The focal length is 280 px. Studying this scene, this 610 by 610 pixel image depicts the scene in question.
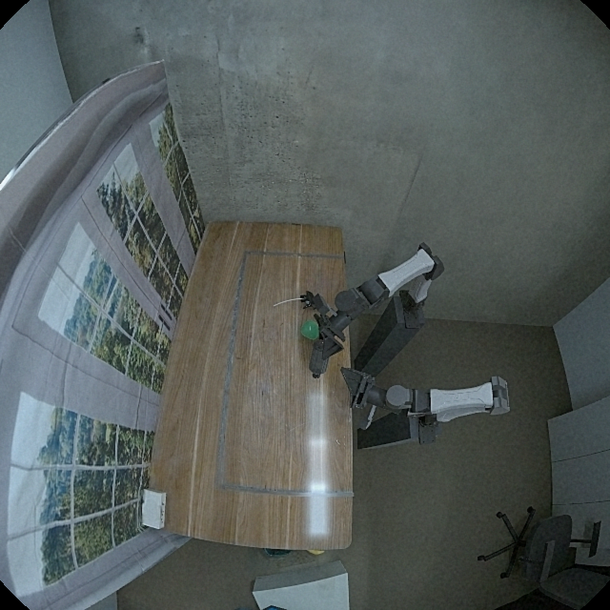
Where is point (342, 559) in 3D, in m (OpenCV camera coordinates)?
(0.239, 1.621, 1.274)

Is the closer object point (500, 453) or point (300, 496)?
point (300, 496)

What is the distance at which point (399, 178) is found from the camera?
118.9 centimetres

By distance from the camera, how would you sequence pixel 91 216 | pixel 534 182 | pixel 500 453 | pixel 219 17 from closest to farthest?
pixel 91 216, pixel 219 17, pixel 534 182, pixel 500 453

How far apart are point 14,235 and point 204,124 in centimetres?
95.9

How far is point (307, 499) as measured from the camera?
81.2 centimetres

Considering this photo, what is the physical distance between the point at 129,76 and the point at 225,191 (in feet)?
2.607

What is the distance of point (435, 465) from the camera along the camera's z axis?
5.319 feet

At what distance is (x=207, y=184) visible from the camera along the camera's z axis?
1.264 m

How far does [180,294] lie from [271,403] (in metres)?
0.630

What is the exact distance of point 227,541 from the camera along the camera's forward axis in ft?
2.315

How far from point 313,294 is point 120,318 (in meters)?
0.795

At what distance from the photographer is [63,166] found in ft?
1.263

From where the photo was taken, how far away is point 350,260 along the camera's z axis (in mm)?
1708

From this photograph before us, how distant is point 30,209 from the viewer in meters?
0.316

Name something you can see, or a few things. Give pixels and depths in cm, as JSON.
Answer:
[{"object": "white box", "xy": [152, 498], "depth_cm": 71.8}, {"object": "translucent grey bottle", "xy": [320, 368], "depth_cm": 88.9}]

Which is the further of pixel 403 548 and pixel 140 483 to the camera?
pixel 403 548

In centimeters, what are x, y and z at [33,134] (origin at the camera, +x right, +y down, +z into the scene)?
(-111.0, -69.7, 61.8)
